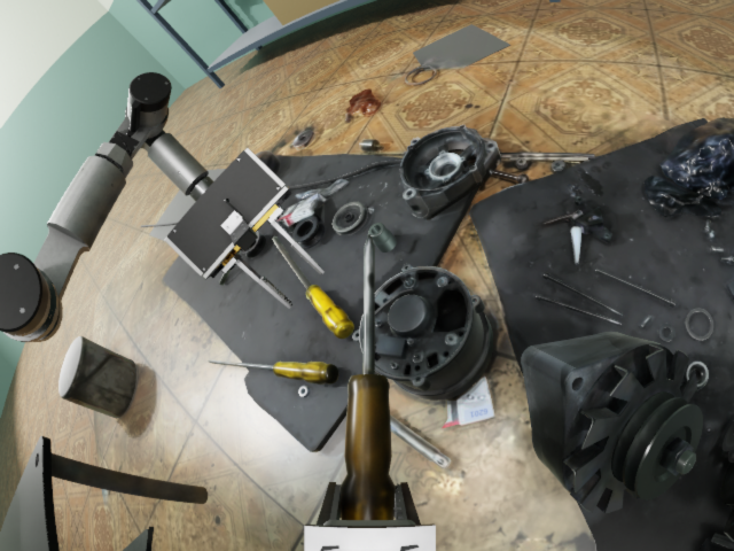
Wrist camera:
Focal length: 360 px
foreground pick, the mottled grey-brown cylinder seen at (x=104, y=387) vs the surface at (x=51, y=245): The surface at (x=51, y=245).
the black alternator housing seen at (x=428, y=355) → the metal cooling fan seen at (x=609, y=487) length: 197 millimeters.
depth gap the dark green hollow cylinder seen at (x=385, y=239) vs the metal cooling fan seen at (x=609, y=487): 312 millimeters.
